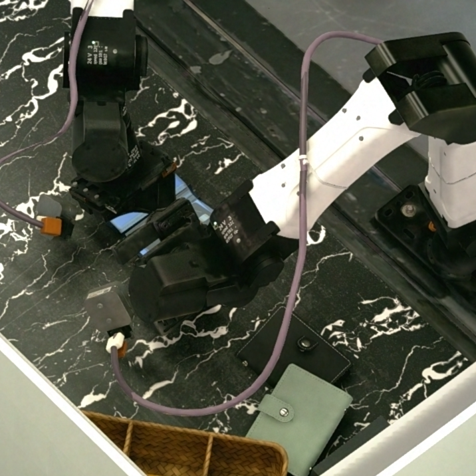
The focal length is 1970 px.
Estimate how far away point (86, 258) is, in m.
2.184
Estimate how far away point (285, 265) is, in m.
2.208
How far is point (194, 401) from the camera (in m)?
2.108
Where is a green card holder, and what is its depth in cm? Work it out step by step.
Location: (298, 415)
Edge pixels: (262, 400), (329, 439)
Apparent size = √((329 − 262)² + (439 − 400)²) = 78 px
Real size ≈ 8.3 cm
Depth = focal length × real size / apparent size = 1970 × 8.3 / 78 = 209.6 cm
